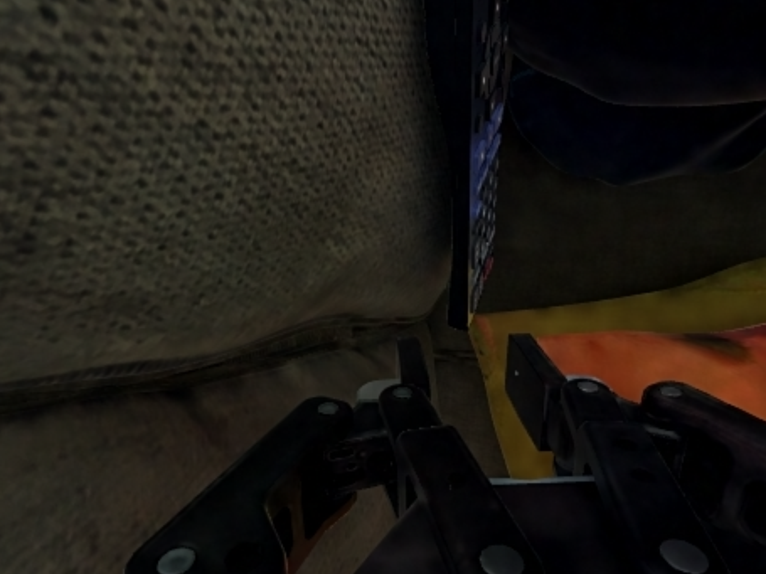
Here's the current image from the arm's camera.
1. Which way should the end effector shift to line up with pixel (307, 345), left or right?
Hmm, left.
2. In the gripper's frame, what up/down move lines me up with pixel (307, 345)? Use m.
You'd move 0.023 m down.
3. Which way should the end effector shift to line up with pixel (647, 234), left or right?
Hmm, right.
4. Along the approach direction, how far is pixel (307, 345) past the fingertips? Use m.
About 0.066 m along the axis.
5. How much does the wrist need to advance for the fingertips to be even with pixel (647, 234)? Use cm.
18.6 cm in the pointing direction.
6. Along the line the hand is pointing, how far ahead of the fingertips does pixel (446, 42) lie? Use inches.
0.2 in.
